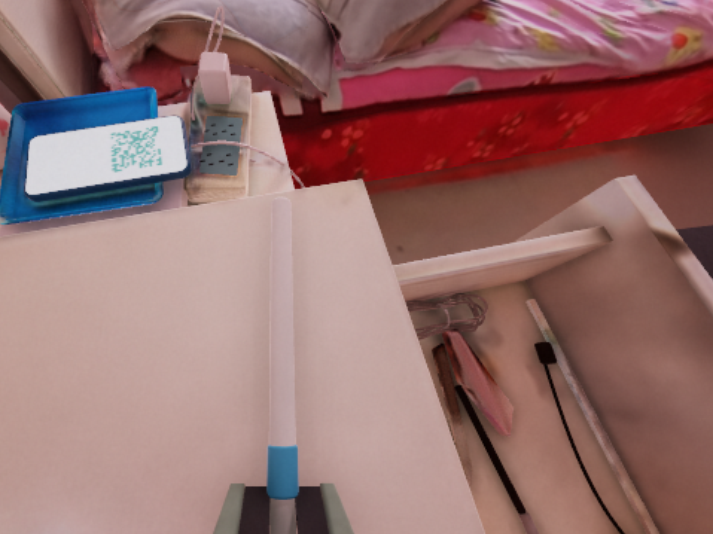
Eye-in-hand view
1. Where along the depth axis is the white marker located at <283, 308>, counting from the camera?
11.5cm from the camera.
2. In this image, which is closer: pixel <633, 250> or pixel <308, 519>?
Pretty sure it's pixel <308, 519>.
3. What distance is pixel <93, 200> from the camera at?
The camera is 25.9cm from pixel <93, 200>.
